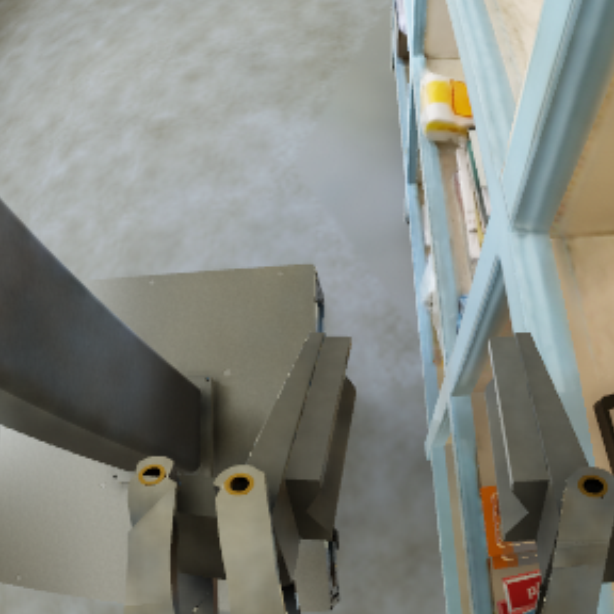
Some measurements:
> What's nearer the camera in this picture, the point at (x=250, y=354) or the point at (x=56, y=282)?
point at (x=56, y=282)
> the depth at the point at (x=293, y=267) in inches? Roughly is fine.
37
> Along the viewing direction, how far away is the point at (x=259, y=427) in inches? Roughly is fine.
33
